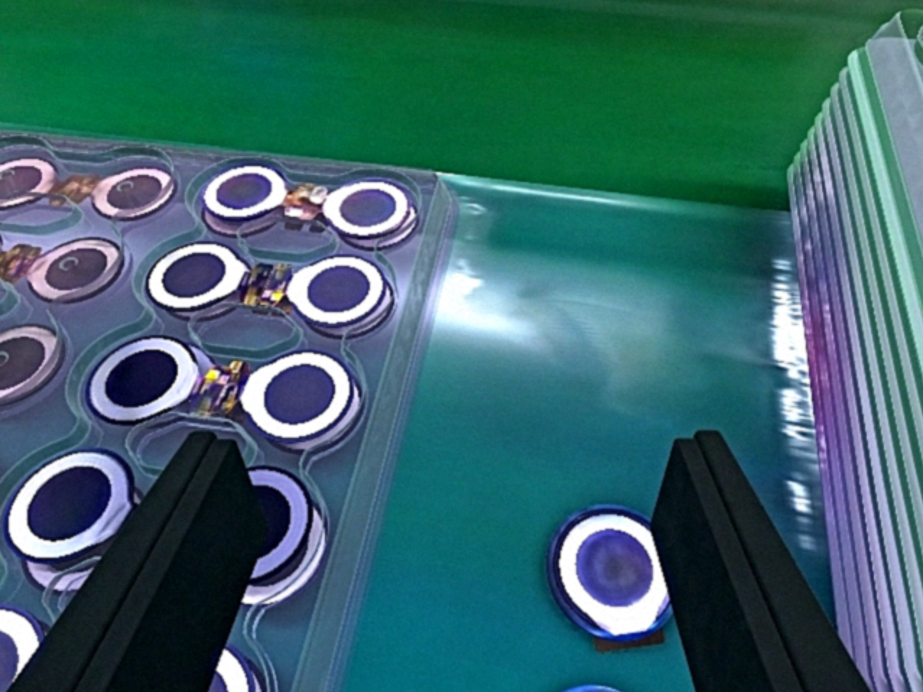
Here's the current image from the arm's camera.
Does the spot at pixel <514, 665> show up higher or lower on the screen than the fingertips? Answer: In the camera image, the spot at pixel <514, 665> appears lower than the fingertips.
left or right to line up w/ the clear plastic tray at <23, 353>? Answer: Left, no doubt.
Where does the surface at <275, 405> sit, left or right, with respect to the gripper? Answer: Should be left.
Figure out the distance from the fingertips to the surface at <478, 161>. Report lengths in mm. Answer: Looks like 312 mm.
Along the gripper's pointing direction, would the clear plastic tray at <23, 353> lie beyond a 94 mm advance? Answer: yes
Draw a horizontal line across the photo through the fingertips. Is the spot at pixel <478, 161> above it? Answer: Yes.
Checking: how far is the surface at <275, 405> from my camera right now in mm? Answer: The camera is 222 mm from the surface at <275, 405>.
